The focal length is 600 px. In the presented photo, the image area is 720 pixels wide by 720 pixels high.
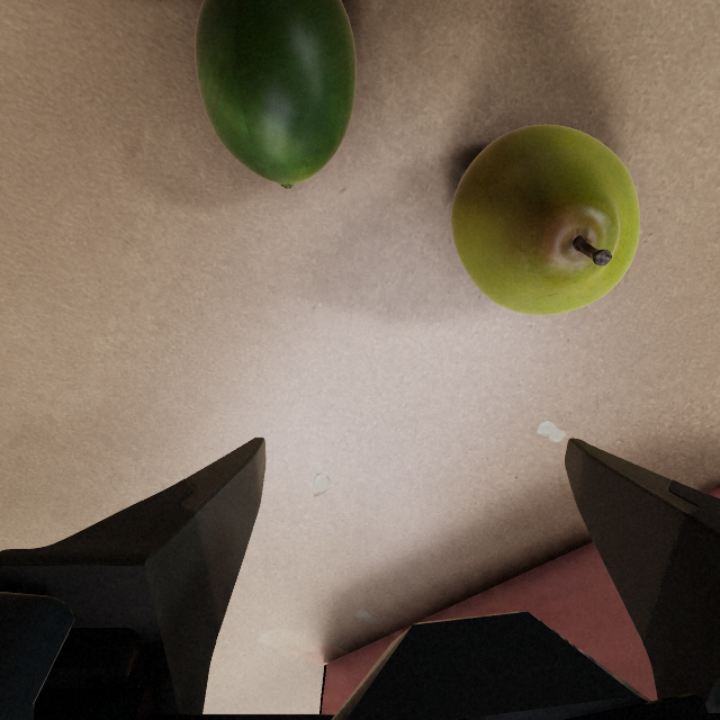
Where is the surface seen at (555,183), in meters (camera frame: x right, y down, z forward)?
(0.065, -0.059, 0.201)

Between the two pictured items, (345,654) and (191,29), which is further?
(345,654)

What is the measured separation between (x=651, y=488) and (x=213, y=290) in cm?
23.0

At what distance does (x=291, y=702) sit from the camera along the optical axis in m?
0.463

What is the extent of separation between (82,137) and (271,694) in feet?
1.337

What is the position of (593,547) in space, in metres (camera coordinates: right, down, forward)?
(0.145, 0.117, 0.373)

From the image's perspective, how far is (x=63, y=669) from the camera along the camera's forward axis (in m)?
0.091

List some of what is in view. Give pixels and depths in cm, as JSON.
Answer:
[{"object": "dark green lime", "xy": [253, 66], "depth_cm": 20.0}, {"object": "green pear", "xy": [543, 205], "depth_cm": 19.9}]

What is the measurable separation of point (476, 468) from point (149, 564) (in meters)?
0.280

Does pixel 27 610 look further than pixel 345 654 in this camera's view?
No

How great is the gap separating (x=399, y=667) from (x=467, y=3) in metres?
0.248

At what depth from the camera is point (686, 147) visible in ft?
0.868

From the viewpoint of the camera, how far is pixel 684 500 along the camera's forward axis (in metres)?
0.117

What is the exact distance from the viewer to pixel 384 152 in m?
0.267

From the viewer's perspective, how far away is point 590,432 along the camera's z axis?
0.338m

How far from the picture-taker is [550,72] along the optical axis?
25.1cm

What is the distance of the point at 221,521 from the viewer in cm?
12.4

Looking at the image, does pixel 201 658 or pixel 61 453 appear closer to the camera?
pixel 201 658
